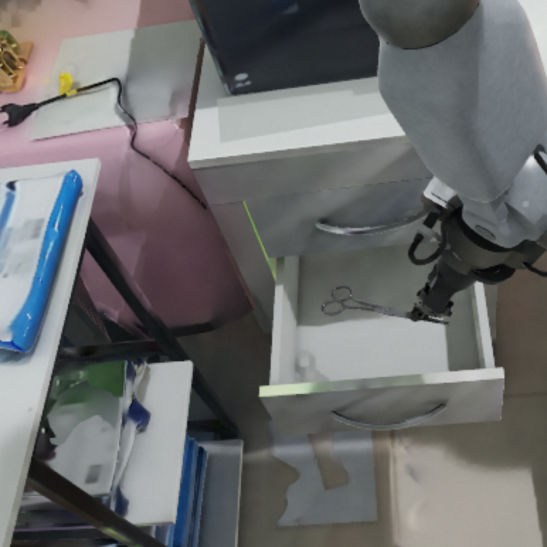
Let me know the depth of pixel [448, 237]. ~67.2 cm
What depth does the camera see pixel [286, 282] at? ~106.7 cm
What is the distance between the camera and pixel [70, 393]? ~112.6 cm
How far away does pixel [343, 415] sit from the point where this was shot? ~95.2 cm
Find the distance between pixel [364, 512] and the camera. ~134.6 cm
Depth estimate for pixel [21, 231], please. ~85.8 cm
